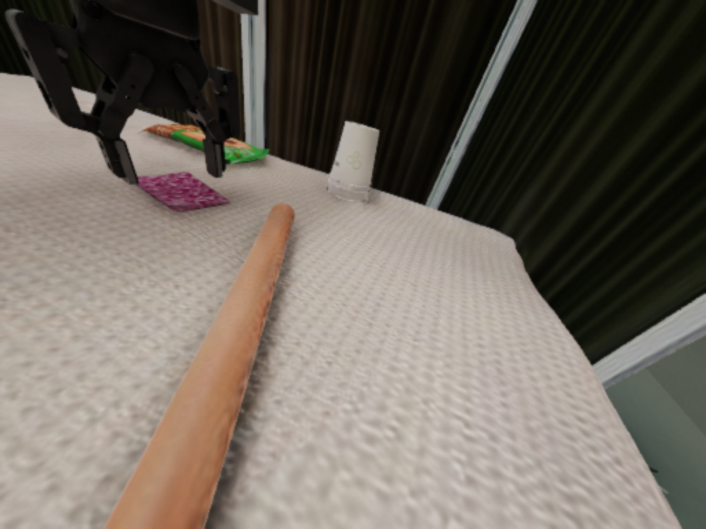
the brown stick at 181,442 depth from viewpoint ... 7 centimetres
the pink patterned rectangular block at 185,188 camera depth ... 25 centimetres
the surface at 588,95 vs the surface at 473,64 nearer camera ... the surface at 588,95
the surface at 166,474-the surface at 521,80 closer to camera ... the surface at 166,474
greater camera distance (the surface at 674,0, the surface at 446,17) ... the surface at 446,17
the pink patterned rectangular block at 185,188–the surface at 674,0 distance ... 59 centimetres
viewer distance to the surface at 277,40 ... 46 centimetres
